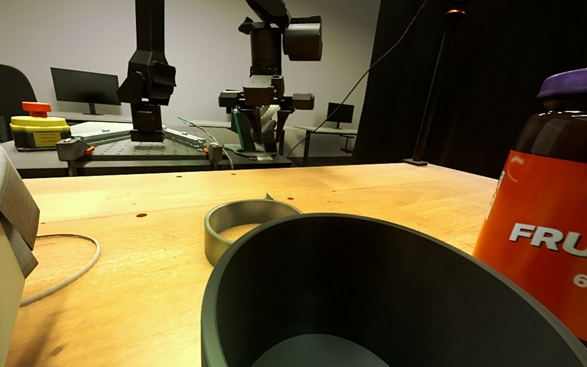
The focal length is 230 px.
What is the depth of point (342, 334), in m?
0.110
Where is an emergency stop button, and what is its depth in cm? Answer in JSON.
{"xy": [43, 135], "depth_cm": 46.5}
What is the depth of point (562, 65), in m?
0.458
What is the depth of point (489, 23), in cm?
54.8
